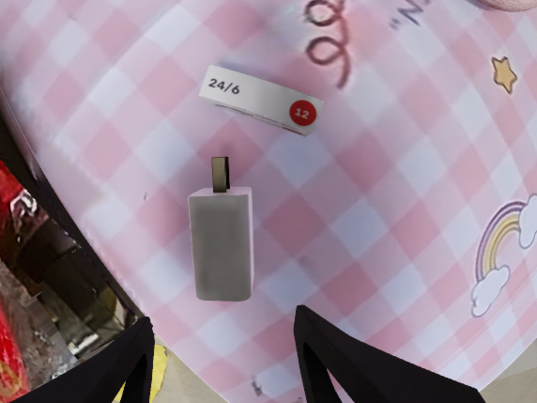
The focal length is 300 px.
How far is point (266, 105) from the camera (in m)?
0.120
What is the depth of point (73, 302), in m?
0.155
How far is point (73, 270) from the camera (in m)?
0.151
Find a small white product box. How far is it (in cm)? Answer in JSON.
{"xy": [280, 109], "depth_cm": 11.9}
